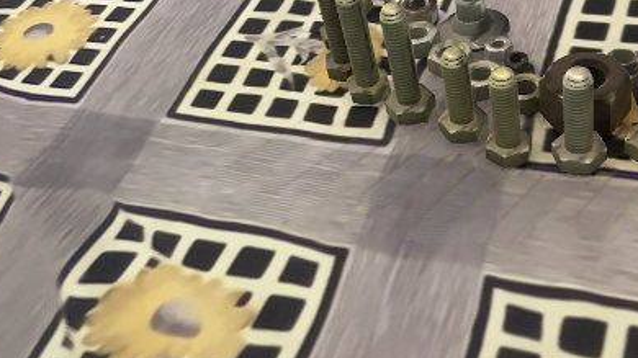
(1) what depth is the surface at (453, 107) at
a. 4.6 centimeters b. 38.5 centimeters c. 9.3 centimeters d. 18.9 centimeters
Solution: b.
(2) Give me the depth of the surface at (399, 144).
a. 22.8 centimeters b. 124.8 centimeters c. 40.2 centimeters d. 70.9 centimeters
Solution: c.
(3) What's the camera depth reading for the surface at (604, 174)?
a. 52.2 centimeters b. 36.6 centimeters
Solution: b.
(4) Which is nearest the camera out of the surface at (242, 299) and the surface at (341, 66)?
a. the surface at (242, 299) b. the surface at (341, 66)
Solution: a.
(5) Determine the distance from the surface at (399, 144) to the surface at (242, 299).
a. 3.9 centimeters b. 10.0 centimeters c. 16.0 centimeters d. 6.2 centimeters
Solution: b.
(6) The surface at (305, 286) is how far from the surface at (604, 174)?
a. 12.6 centimeters b. 2.7 centimeters c. 27.4 centimeters d. 5.8 centimeters
Solution: a.
